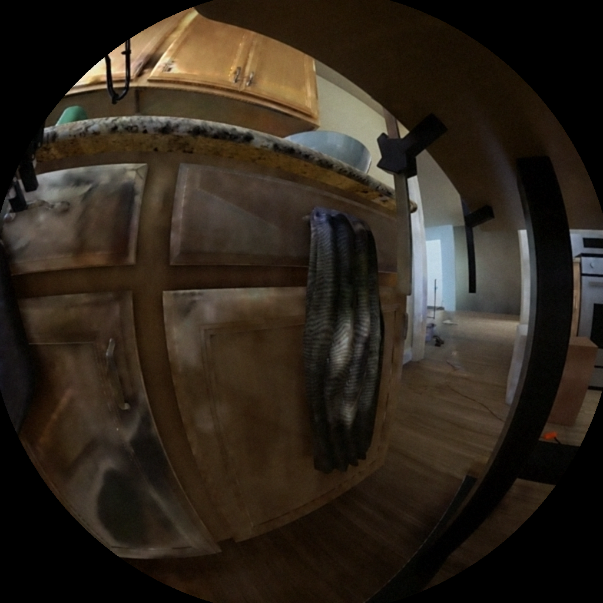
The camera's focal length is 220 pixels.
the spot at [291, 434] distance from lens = 32.7 cm
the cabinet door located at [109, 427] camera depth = 16.3 cm
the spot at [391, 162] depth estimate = 16.0 cm
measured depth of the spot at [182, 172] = 20.9 cm
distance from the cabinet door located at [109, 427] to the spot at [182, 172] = 33.9 cm
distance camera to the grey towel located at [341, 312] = 27.5 cm
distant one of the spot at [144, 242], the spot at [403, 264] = The spot at [144, 242]
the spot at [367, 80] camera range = 9.2 cm
